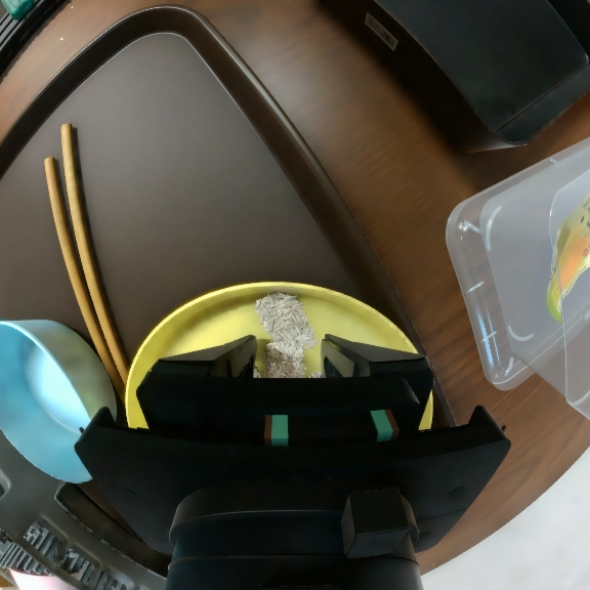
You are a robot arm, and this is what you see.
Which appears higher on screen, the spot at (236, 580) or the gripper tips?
the gripper tips
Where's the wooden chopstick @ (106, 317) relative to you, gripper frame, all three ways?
left by 10.9 centimeters, up by 1.2 centimeters, forward by 0.6 centimeters
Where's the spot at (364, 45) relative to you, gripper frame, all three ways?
right by 4.7 centimeters, up by 17.5 centimeters, forward by 4.2 centimeters
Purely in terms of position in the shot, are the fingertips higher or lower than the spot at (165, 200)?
lower
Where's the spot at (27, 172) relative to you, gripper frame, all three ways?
left by 18.6 centimeters, up by 11.2 centimeters, forward by 2.7 centimeters
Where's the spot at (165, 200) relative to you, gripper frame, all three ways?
left by 6.7 centimeters, up by 7.6 centimeters, forward by 2.2 centimeters
